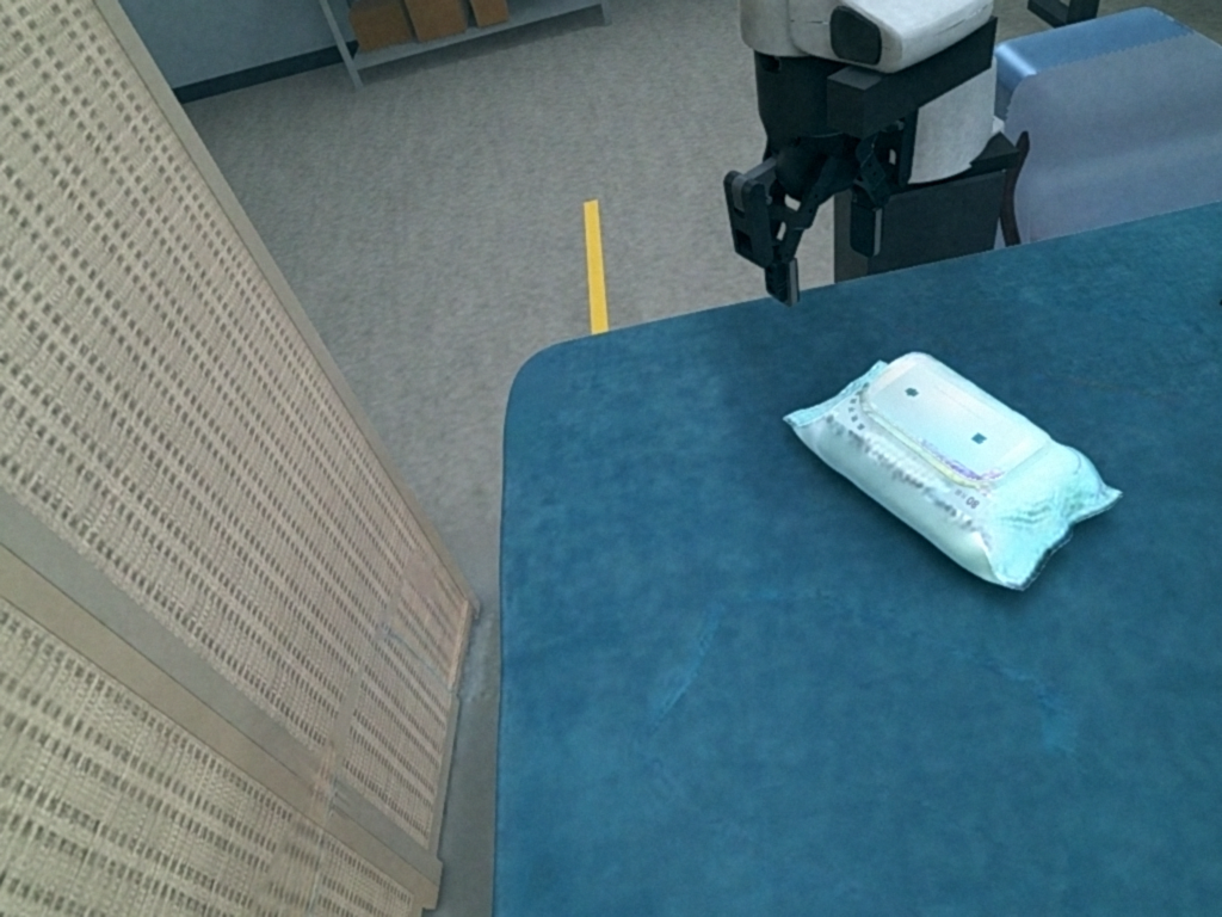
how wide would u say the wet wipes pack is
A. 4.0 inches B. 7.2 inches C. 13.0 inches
A. 4.0 inches
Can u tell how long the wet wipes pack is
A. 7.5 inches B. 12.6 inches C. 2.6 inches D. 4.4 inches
A. 7.5 inches
